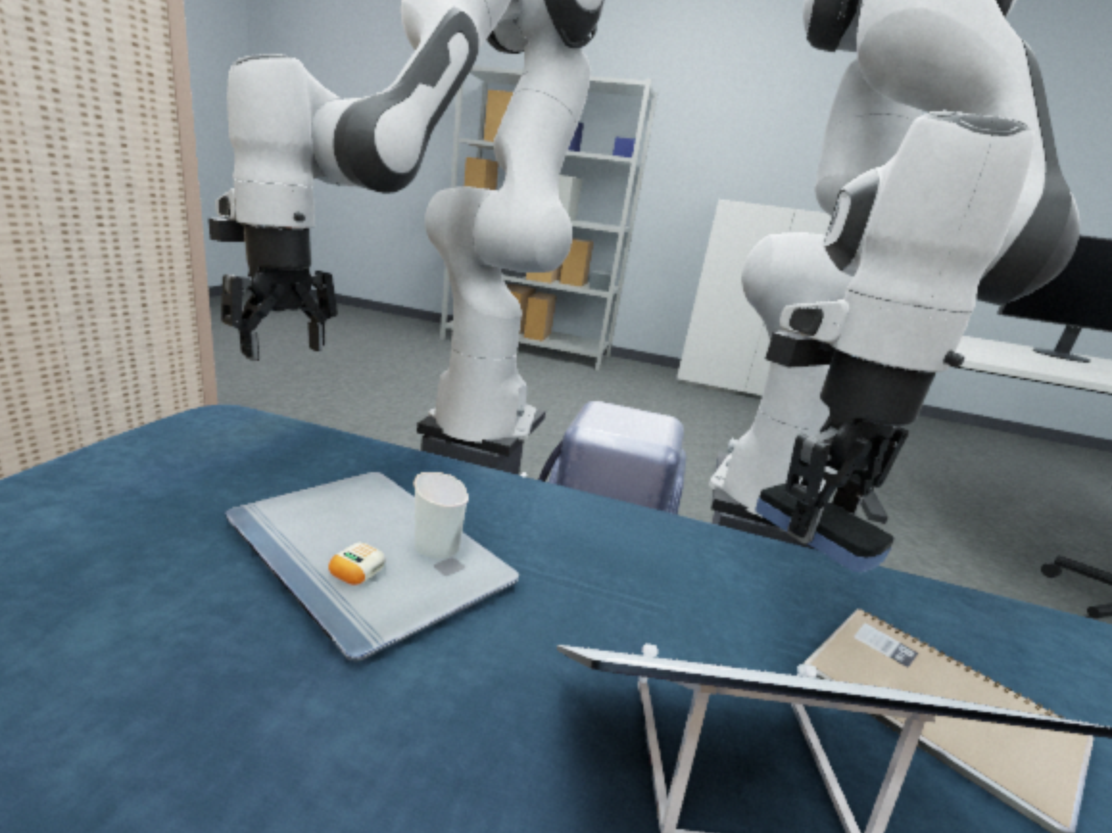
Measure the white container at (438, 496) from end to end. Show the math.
True span ≈ 10.1 cm
Endpoints: (440, 472), (440, 558)
Span in pixels = 558 - 472 = 86 px
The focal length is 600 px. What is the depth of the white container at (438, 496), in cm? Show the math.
Distance = focal length · true span / span in pixels = 600 · 10.1 / 86 = 70.5 cm
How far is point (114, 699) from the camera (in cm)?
47.2
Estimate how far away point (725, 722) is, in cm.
52.5
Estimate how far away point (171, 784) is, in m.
0.416
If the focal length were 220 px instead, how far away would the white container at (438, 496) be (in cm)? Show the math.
Distance = focal length · true span / span in pixels = 220 · 10.1 / 86 = 25.8 cm
